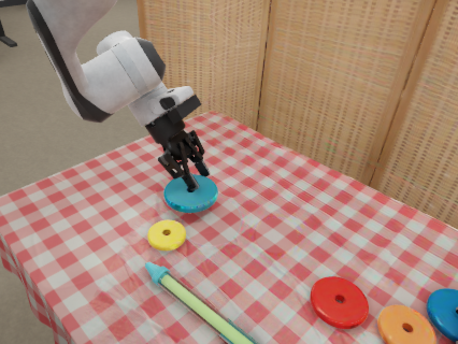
The estimated width of the yellow ring disc at (159, 228) is 0.077 m.
